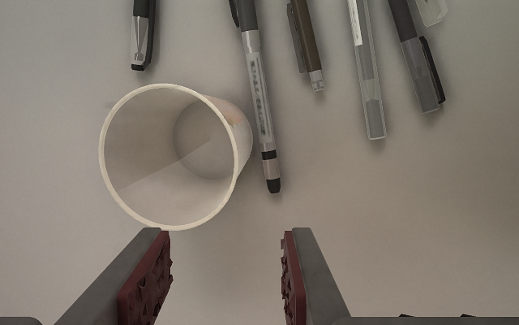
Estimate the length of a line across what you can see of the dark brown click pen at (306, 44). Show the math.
True size ≈ 1.2 cm
Edges: (294, 47), (316, 42)
Size in pixels = √((316 - 294)² + (47 - 42)²) = 23 px
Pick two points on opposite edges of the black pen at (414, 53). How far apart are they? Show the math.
True size ≈ 1.3 cm
Edges: (404, 57), (429, 49)
Size in pixels = √((429 - 404)² + (57 - 49)²) = 26 px
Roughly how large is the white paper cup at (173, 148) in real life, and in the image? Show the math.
True size ≈ 7.6 cm
Edges: (148, 225), (193, 90)
Size in pixels = √((193 - 148)² + (225 - 90)²) = 142 px
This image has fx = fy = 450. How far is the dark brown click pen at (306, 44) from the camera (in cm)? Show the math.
Depth = focal length · true size / size in pixels = 450 · 1.2 / 23 = 23.5 cm
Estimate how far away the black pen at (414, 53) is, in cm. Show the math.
Depth = focal length · true size / size in pixels = 450 · 1.3 / 26 = 22.5 cm
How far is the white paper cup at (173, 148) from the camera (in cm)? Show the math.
Depth = focal length · true size / size in pixels = 450 · 7.6 / 142 = 24.1 cm
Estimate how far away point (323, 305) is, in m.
0.080
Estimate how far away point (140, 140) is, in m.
0.246
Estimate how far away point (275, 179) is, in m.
0.266
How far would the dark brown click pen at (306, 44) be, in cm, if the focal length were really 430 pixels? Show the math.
Depth = focal length · true size / size in pixels = 430 · 1.2 / 23 = 22.4 cm
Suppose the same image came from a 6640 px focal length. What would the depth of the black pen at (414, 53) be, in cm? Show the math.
Depth = focal length · true size / size in pixels = 6640 · 1.3 / 26 = 332.0 cm
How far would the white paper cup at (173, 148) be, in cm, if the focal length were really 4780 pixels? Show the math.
Depth = focal length · true size / size in pixels = 4780 · 7.6 / 142 = 255.8 cm
